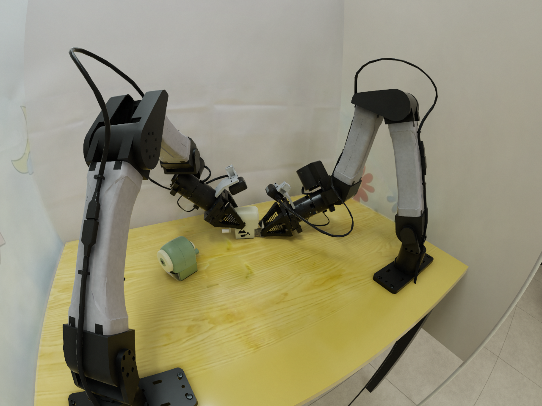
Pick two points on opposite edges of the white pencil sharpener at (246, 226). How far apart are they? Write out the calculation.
True size ≈ 8.5 cm
Opposite edges: (246, 206), (247, 238)
Apparent size = √((247 − 246)² + (238 − 206)²) = 32 px
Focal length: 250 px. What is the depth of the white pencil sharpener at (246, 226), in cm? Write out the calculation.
Distance = focal length × true size / apparent size = 250 × 8.5 / 32 = 66.4 cm
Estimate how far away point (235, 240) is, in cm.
64.6
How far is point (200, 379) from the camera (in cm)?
30.2
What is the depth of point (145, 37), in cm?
49.7
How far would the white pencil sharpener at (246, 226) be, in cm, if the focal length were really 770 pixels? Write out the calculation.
Distance = focal length × true size / apparent size = 770 × 8.5 / 32 = 204.5 cm
